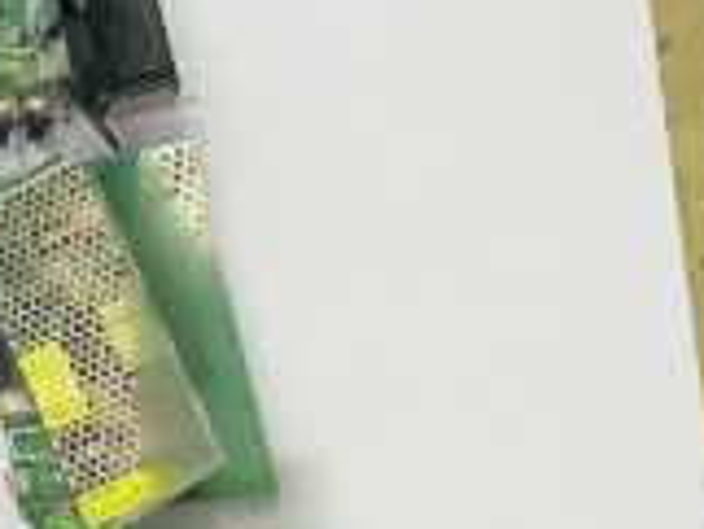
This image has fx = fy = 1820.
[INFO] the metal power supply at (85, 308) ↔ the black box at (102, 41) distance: 17.2 cm.
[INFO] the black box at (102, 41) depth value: 99.9 cm.
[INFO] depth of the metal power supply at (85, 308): 90.8 cm.
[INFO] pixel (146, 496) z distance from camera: 88.6 cm.
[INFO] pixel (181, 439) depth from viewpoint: 89.0 cm.
